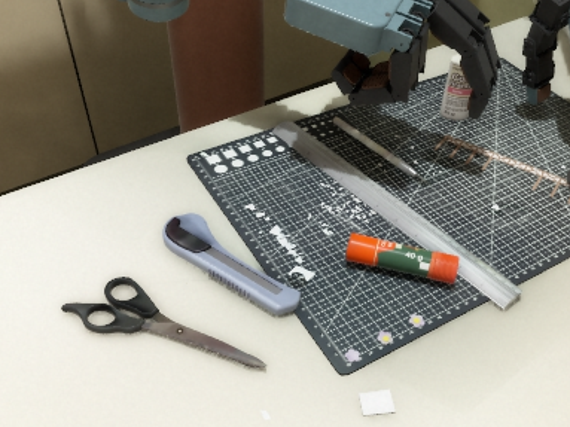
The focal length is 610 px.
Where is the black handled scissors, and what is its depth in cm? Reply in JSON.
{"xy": [151, 310], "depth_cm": 49.2}
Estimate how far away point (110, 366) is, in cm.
46.5
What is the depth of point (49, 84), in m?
1.39
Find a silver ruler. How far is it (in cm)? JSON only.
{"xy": [478, 277], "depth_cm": 53.5}
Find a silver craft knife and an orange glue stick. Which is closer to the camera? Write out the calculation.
Silver craft knife: at (347, 128), depth ≈ 67.3 cm
Orange glue stick: at (423, 265), depth ≈ 52.0 cm
Depths: 52.0 < 67.3
Closer: orange glue stick
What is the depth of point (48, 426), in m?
0.43
